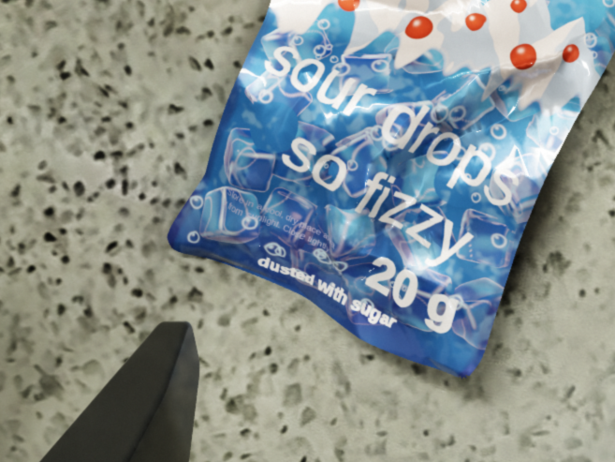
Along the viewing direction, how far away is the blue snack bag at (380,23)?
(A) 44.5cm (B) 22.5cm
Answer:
(B) 22.5cm
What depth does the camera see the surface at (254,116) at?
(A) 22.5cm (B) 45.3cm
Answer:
(A) 22.5cm
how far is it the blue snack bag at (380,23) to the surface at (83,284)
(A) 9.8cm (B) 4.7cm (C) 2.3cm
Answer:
(A) 9.8cm
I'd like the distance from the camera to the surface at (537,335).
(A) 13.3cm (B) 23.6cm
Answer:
(B) 23.6cm
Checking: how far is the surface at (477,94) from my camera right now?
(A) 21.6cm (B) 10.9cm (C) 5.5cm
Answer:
(A) 21.6cm
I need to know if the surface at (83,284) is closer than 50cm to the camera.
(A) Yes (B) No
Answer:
(A) Yes
